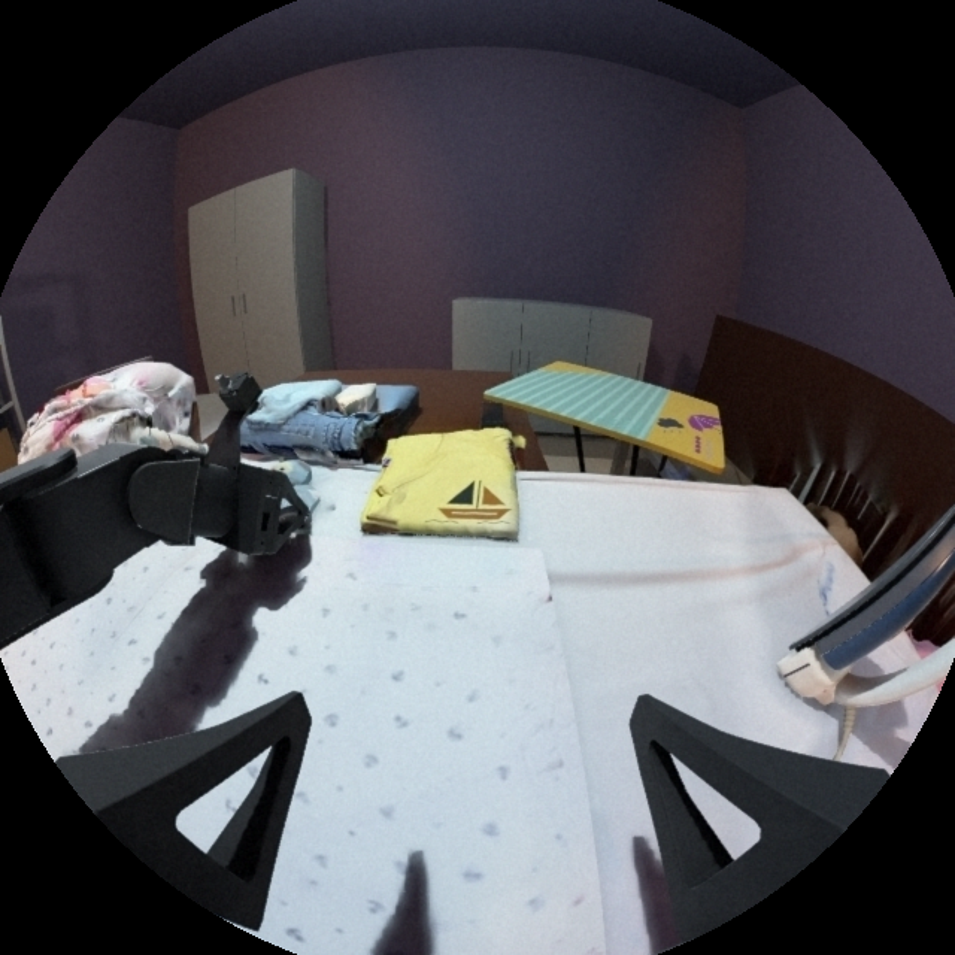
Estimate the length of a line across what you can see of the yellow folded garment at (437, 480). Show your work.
True size ≈ 15.0 cm
Edges: (377, 477), (515, 484)
Size in the image = √((515 − 377)² + (484 − 477)²) = 138 px
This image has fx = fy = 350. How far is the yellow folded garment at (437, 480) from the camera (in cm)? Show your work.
Depth = focal length × true size ÷ size in the image = 350 × 15.0 ÷ 138 = 38.0 cm
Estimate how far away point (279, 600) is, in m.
0.236
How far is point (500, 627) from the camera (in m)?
0.231
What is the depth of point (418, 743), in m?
0.157
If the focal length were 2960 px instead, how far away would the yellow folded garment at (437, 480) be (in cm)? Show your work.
Depth = focal length × true size ÷ size in the image = 2960 × 15.0 ÷ 138 = 321.7 cm
